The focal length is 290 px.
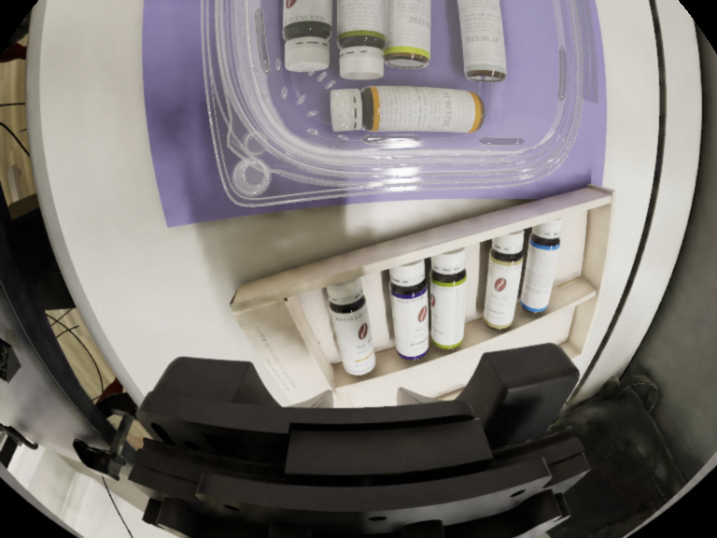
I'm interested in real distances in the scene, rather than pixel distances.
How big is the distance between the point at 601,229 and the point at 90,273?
411 mm

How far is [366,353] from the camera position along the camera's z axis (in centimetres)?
18.7

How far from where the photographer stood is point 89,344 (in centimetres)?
100.1

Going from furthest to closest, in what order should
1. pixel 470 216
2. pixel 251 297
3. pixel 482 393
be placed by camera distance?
pixel 470 216
pixel 251 297
pixel 482 393

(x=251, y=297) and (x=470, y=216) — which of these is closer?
(x=251, y=297)

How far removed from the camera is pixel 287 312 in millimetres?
161

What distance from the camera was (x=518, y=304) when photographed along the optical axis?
0.705 feet

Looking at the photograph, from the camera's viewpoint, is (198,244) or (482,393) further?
(198,244)

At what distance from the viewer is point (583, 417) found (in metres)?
0.317

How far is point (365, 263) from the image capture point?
0.157 metres

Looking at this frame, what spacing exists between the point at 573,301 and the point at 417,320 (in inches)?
5.76

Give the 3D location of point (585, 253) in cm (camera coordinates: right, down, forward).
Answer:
(20.2, -1.4, 20.0)

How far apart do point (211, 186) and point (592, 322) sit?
33.3 cm

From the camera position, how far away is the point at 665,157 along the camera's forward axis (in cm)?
17.0

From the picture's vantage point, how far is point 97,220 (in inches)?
5.61

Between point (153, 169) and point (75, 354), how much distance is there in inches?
71.54

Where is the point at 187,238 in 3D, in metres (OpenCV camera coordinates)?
(-0.109, -0.019, 0.160)
